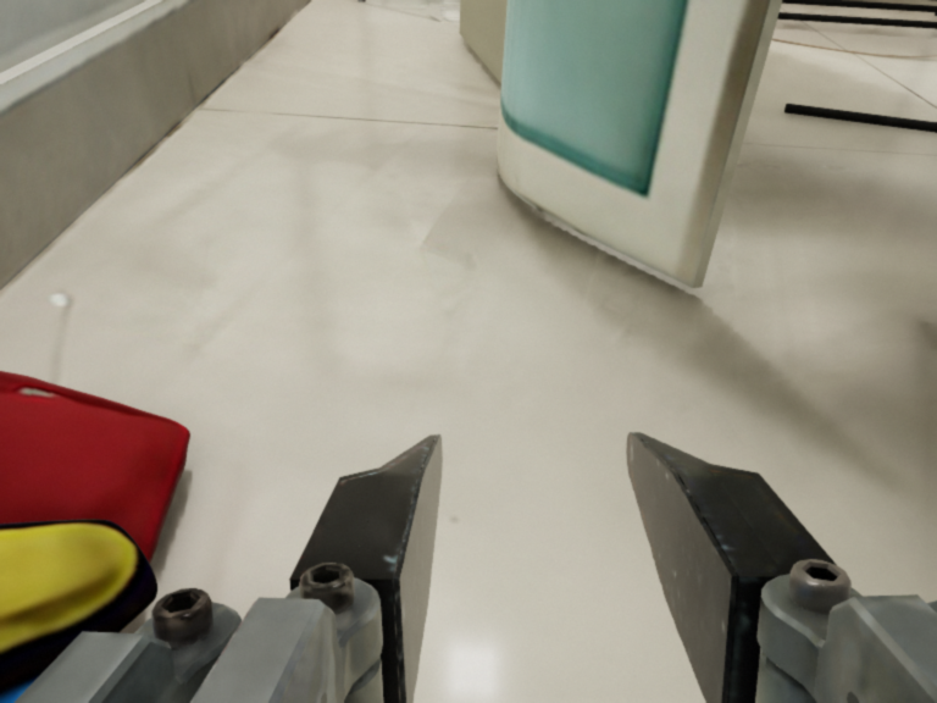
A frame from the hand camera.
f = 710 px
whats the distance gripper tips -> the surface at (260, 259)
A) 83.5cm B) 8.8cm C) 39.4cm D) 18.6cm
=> C
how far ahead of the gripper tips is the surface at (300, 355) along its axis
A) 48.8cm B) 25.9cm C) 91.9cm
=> B
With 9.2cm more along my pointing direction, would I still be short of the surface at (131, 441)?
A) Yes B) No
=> A
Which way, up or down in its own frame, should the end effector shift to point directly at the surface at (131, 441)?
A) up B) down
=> B
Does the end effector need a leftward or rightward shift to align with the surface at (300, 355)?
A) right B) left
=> B
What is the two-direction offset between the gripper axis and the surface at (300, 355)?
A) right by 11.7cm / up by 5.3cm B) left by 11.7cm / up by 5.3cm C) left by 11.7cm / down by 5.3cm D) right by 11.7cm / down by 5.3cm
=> C
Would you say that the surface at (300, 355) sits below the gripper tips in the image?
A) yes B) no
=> B
